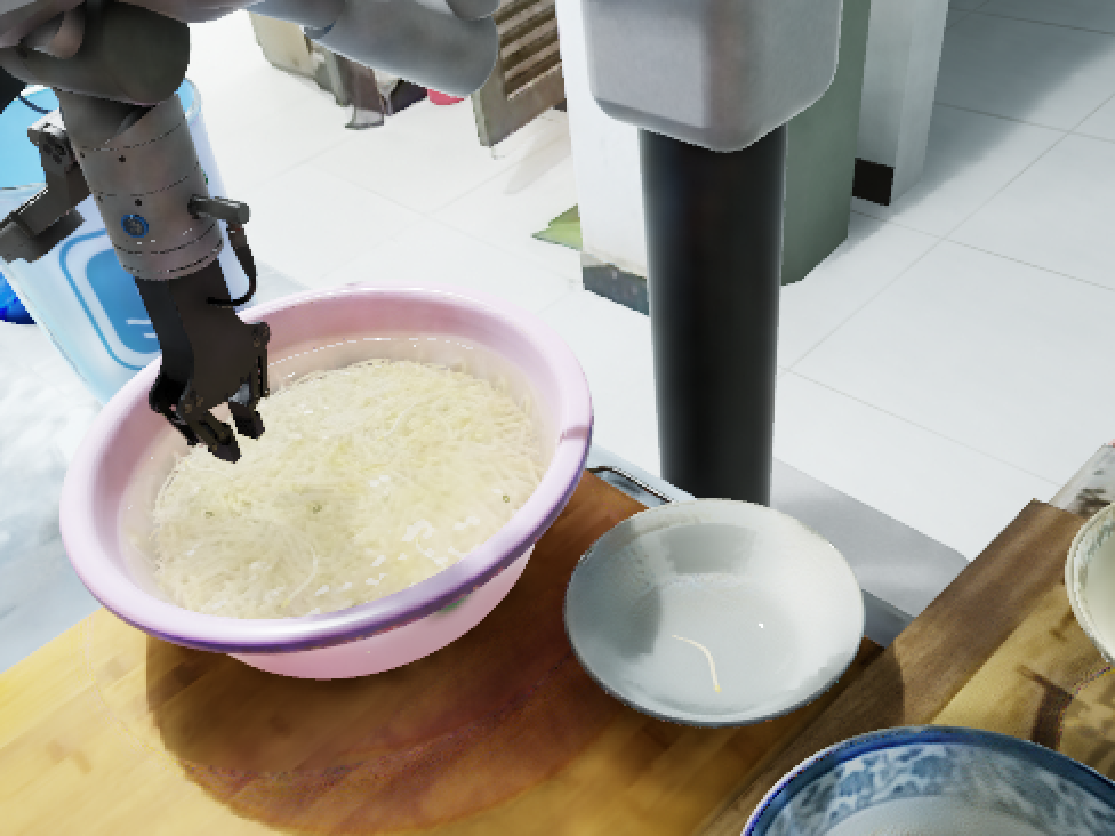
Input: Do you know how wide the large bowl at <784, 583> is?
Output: 17.2 centimetres
